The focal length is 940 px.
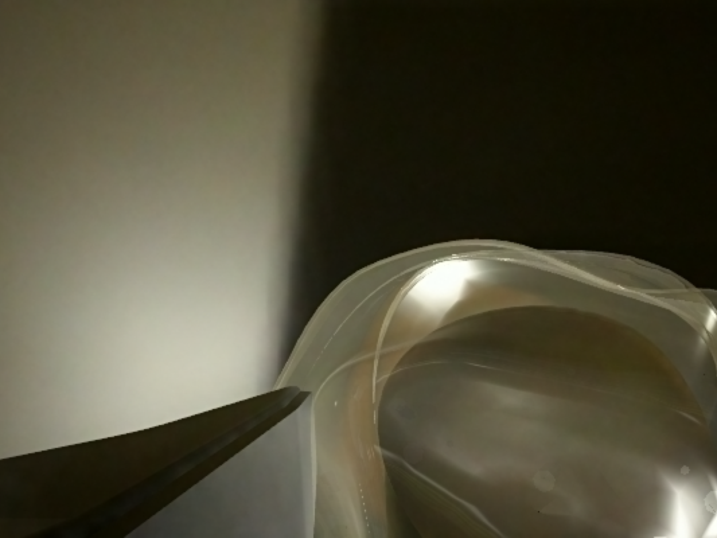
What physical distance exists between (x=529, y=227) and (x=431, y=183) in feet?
0.039

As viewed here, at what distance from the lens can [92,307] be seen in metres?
0.105

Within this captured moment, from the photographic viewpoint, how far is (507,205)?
10.4cm

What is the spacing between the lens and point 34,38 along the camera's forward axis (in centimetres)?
10.3

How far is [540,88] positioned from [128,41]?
0.045 metres

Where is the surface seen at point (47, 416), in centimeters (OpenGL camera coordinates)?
(-3.5, -1.7, -10.6)

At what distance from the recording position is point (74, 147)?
0.341ft

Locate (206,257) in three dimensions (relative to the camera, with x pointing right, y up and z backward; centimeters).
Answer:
(-1.7, 0.1, -10.5)

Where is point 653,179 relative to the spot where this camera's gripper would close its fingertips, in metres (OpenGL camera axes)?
(0.018, 0.025, -0.014)

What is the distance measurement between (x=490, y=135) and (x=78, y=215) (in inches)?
1.82

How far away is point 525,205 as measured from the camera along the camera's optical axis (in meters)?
0.104

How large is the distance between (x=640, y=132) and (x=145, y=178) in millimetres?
55

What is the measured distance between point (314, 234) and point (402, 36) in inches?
0.93

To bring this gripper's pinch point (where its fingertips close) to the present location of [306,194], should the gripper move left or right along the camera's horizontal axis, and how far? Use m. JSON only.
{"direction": "left", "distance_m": 0.020}

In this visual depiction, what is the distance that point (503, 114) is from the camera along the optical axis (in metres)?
0.103

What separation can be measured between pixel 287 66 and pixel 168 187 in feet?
0.061

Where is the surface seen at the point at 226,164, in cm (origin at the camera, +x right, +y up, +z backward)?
(-1.4, 1.1, -10.4)

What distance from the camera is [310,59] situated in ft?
0.337

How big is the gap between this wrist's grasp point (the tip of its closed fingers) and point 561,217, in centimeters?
2.6

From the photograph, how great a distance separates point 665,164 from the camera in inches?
4.07

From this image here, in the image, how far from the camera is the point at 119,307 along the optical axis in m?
0.105
